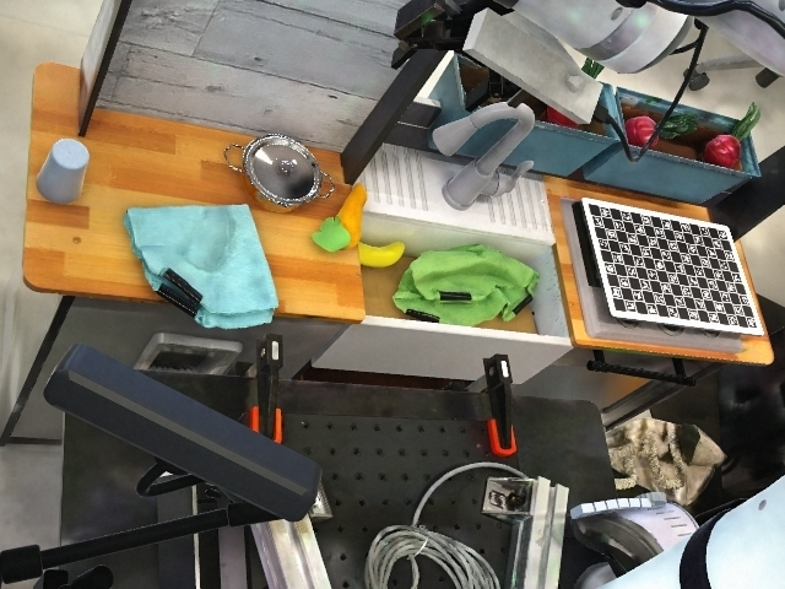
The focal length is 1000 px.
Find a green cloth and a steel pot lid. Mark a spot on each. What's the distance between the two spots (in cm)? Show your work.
Green cloth: at (488, 287), depth ≈ 145.3 cm
Steel pot lid: at (269, 161), depth ≈ 122.6 cm
Difference in the image plane ≈ 31.7 cm
Depth difference = 145.3 - 122.6 = 22.7 cm
Straight-line distance = √(difference in the image plane² + depth difference²) = √(31.7² + 22.7²) = 39.0 cm
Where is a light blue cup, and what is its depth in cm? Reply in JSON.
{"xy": [52, 180], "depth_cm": 107.0}
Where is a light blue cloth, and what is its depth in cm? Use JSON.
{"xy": [180, 247], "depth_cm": 113.8}
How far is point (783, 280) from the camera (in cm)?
266.1
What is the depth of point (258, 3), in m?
1.072
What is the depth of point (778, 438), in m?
2.102
